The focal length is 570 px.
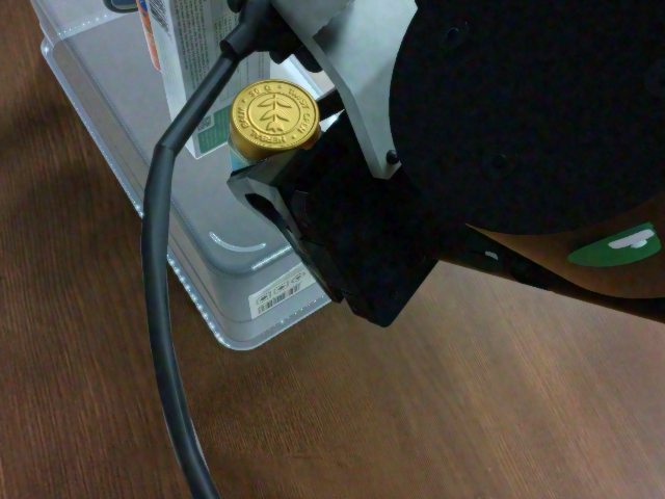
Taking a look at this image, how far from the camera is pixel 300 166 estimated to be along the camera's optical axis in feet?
0.635

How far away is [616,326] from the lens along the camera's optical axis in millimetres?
409

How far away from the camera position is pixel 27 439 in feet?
1.117

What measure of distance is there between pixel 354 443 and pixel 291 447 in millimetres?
40

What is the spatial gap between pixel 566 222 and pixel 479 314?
33.6cm

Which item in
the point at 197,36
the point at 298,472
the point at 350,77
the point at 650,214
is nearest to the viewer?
the point at 650,214

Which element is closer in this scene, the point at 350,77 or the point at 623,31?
the point at 623,31

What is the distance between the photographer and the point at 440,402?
37.4 centimetres

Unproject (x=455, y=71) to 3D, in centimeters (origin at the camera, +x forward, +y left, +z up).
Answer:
(9.7, -2.1, 3.0)

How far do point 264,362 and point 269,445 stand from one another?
5.2 centimetres

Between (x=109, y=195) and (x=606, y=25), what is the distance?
391mm

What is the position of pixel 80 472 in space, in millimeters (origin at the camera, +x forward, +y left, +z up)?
(335, 149, -132)

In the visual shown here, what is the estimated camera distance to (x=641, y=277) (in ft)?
0.341

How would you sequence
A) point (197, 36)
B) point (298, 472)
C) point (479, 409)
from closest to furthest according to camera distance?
1. point (197, 36)
2. point (298, 472)
3. point (479, 409)

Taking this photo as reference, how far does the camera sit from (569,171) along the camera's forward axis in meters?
0.080

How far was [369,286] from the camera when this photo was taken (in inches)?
7.90

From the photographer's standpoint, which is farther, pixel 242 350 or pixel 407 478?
pixel 242 350

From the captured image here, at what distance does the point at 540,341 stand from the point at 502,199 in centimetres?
34.3

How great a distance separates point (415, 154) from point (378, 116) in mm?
80

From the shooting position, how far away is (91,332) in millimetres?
372

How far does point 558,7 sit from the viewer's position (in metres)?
0.087

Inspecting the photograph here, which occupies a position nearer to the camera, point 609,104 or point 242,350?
point 609,104

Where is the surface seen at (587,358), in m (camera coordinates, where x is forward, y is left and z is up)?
(0.397, -0.178, -0.076)
